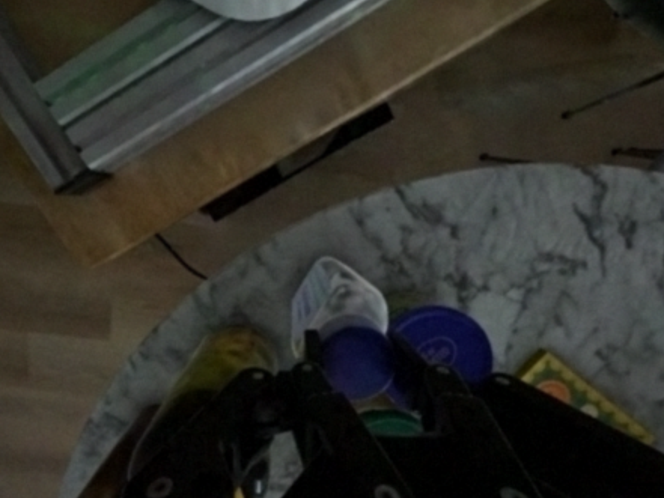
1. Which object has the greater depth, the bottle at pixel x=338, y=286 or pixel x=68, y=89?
pixel x=68, y=89
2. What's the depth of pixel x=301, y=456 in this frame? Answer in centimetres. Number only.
10
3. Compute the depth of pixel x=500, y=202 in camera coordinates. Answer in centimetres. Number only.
30
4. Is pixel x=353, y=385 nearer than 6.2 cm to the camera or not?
nope
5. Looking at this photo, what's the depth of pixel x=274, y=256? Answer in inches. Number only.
11
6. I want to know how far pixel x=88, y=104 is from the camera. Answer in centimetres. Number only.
23
